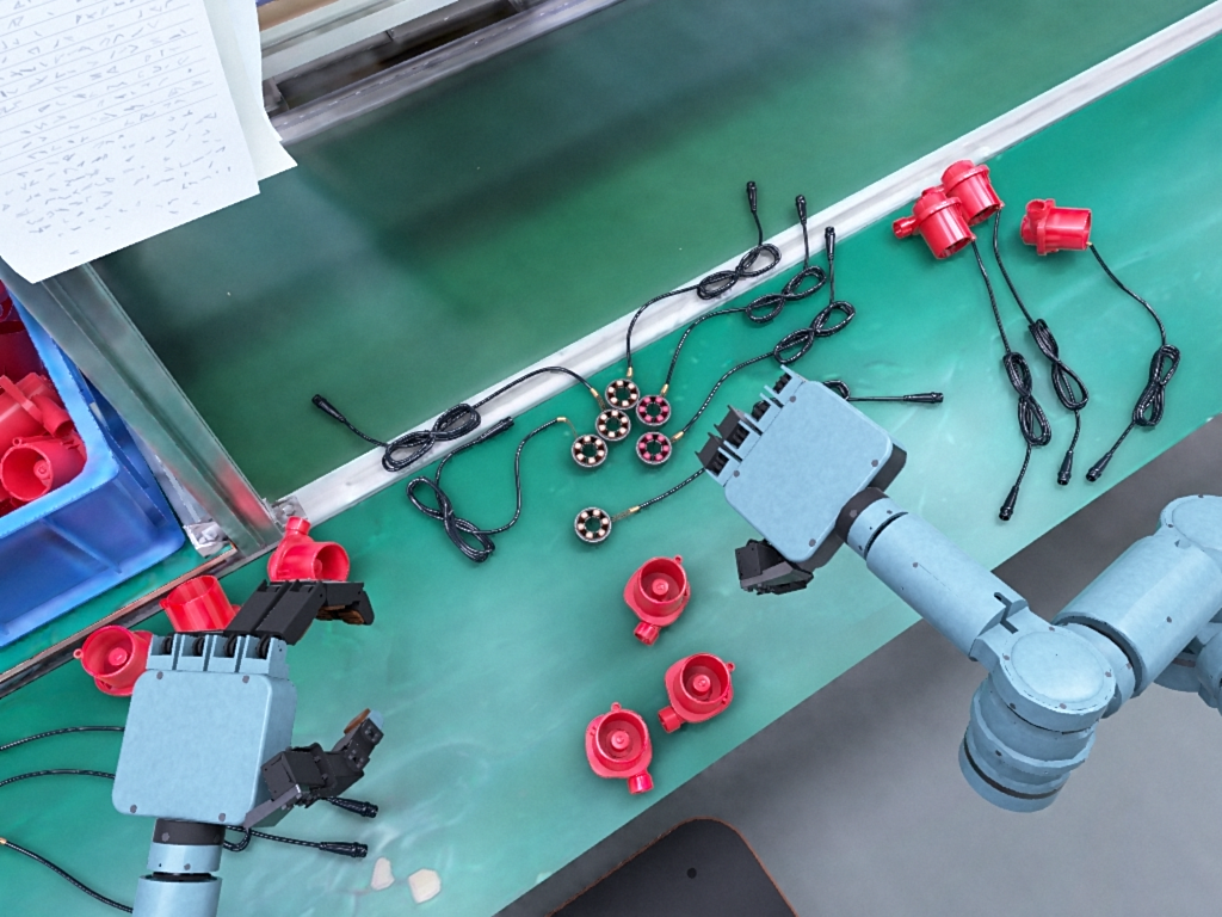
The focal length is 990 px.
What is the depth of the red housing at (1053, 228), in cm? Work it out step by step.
Actual size ≈ 7.7 cm
Endpoints: (1022, 223), (1089, 235)
Size in pixels = √((1089 − 1022)² + (235 − 223)²) = 68 px
Distance from the camera = focal length × actual size / size in pixels = 990 × 7.7 / 68 = 112.1 cm
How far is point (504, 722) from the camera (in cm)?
89.2
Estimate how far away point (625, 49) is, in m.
1.254
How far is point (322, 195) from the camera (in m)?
1.138
